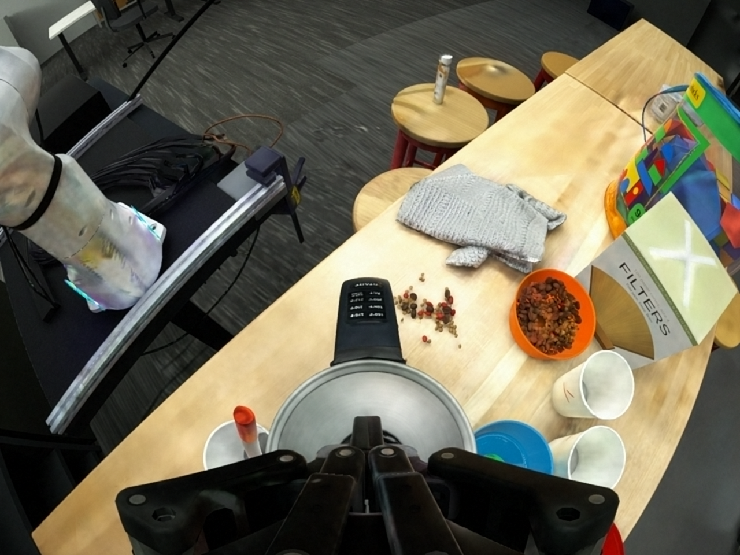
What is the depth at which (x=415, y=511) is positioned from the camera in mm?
61

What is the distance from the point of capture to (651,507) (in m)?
1.030

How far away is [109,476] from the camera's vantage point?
1.070 ft

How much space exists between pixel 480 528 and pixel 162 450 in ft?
1.400

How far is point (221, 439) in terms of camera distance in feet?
0.980

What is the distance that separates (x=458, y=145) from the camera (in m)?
1.016

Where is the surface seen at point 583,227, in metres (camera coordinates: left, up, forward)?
(-0.352, 0.082, 0.494)

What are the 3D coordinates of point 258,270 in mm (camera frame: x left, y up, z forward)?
(509, 33, 1535)

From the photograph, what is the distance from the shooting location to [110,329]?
448 mm

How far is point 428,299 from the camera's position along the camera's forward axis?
442mm

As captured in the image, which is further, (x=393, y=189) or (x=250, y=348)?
(x=393, y=189)

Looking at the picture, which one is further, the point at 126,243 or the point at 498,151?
the point at 498,151

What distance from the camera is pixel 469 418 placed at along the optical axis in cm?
37.7

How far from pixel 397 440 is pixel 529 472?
0.328ft

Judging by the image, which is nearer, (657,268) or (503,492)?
(503,492)

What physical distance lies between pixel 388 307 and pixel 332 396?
0.238ft

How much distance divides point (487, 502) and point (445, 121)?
1.136 m

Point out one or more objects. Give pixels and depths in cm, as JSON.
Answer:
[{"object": "white paper cup", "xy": [581, 393], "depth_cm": 30.0}, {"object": "gray cloth", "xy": [478, 228], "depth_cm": 45.6}]
